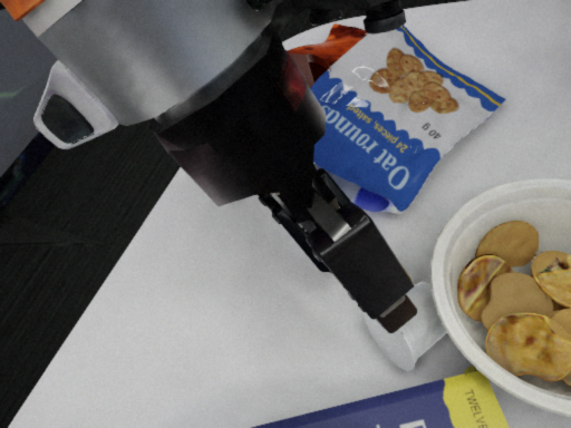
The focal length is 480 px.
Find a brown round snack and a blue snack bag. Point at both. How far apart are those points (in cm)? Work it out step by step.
Brown round snack: at (520, 297), depth ≈ 32.7 cm
Blue snack bag: at (409, 122), depth ≈ 41.9 cm
Offset in the image plane ≈ 14.5 cm
Depth offset = 41.9 − 32.7 = 9.2 cm
Total distance = √(offset in the image plane² + depth offset²) = √(14.5² + 9.2²) = 17.2 cm
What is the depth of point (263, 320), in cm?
37.3
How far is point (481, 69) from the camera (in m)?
0.481
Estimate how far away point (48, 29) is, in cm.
17.5
